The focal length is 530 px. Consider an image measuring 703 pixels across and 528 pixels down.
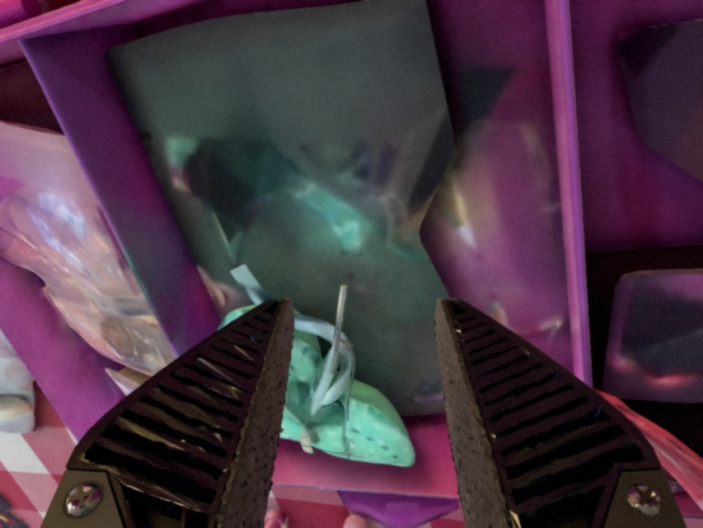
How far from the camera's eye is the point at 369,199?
0.16 metres

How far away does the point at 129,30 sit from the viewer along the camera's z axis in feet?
0.57

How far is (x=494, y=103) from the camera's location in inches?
6.05

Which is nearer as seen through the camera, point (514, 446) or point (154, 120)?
point (514, 446)

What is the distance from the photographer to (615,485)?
80mm

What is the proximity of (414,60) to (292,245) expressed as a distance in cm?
7.1

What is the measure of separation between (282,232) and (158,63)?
0.205 ft

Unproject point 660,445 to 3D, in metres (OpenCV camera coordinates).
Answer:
(0.081, 0.048, 0.136)

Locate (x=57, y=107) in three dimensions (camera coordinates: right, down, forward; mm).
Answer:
(-82, -43, 149)

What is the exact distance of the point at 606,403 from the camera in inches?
3.53

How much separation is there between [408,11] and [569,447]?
109 mm

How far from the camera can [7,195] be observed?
0.18m

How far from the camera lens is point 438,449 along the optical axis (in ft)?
0.64

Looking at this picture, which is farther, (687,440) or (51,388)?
(51,388)

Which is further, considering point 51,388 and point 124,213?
point 51,388

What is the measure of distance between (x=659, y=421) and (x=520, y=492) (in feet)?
0.34

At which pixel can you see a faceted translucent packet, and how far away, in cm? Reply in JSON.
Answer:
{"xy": [680, 318], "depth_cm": 13.2}

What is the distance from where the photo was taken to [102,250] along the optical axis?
0.592 ft
